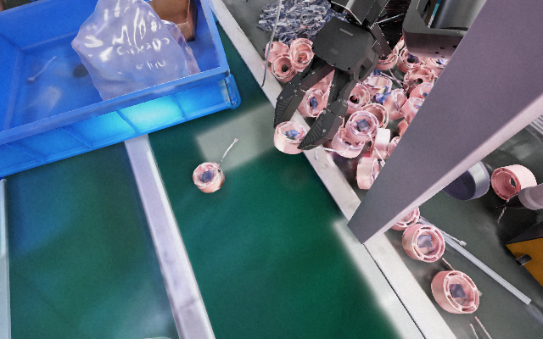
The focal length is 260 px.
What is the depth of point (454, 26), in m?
0.279
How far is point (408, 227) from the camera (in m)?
0.413
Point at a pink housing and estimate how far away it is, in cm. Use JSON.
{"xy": [291, 130], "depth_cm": 42.6}
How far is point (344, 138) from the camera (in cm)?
49.0
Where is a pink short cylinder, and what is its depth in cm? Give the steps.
Pixel: (422, 249)
Endpoints: (419, 260), (427, 225)
Size in pixels = sqrt((427 - 419)**2 + (260 - 225)**2) = 36 px
True size ~ 5.9 cm
Depth = focal length * true size / size in pixels = 260 * 5.9 / 36 = 42.6 cm
